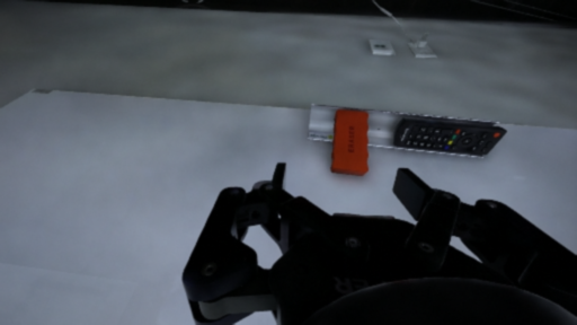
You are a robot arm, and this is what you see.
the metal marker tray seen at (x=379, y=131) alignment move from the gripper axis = 119 millimetres right, 24 millimetres down
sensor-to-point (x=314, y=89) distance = 536 millimetres
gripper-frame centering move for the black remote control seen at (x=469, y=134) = 245 millimetres right, 16 millimetres down
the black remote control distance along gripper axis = 176 millimetres
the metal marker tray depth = 380 millimetres
